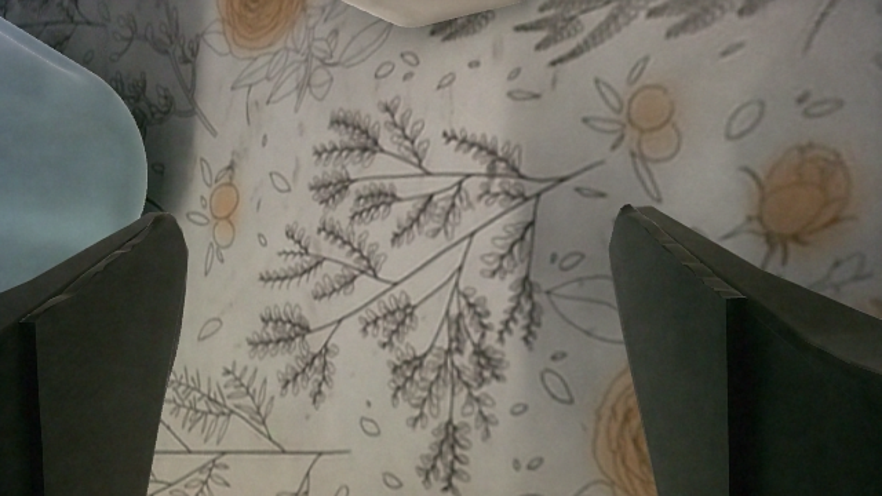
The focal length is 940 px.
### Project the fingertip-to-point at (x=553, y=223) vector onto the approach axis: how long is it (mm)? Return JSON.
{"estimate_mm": 37}

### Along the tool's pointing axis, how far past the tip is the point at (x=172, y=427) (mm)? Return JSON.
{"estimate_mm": 29}

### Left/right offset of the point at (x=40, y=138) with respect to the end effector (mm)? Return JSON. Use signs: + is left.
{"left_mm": 101}

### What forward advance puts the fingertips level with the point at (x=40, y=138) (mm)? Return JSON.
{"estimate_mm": 83}

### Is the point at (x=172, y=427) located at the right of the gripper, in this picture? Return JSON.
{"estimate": false}

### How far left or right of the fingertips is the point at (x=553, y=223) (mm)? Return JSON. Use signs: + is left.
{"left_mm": -33}

